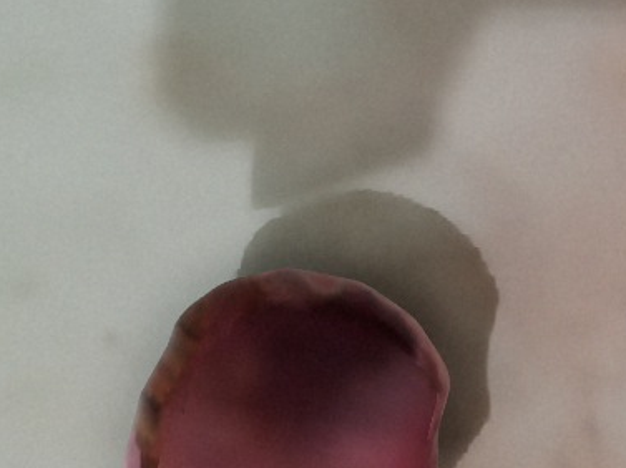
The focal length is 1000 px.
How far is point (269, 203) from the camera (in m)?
0.179
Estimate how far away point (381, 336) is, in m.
0.155
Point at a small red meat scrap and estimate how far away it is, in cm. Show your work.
Pixel: (274, 442)
Endpoints: (144, 386), (438, 448)
Apparent size = √((438 - 144)² + (448 - 386)²) = 300 px
True size ≈ 4.7 cm
Distance from the camera = focal length × true size / apparent size = 1000 × 4.7 / 300 = 15.7 cm
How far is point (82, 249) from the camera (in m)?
0.179
